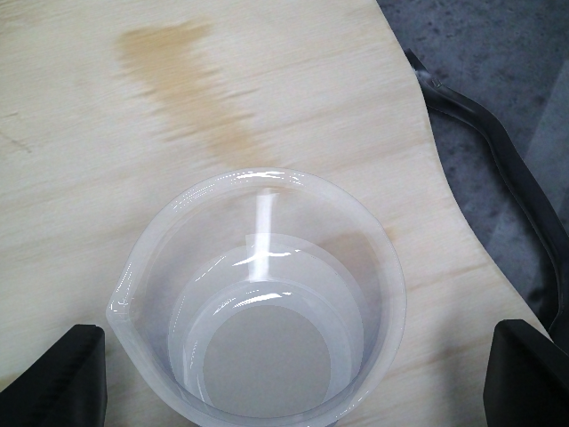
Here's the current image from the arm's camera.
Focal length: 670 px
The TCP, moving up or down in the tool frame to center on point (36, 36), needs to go 4.5cm up.
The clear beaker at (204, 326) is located 2.1cm from the end effector's fingertips.
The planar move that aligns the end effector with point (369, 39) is 2.5cm right and 4.3cm up.
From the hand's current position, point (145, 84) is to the left.
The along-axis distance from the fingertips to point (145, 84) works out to 9.2cm.
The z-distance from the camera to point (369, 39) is 21.5cm.
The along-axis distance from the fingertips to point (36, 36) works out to 10.5cm.
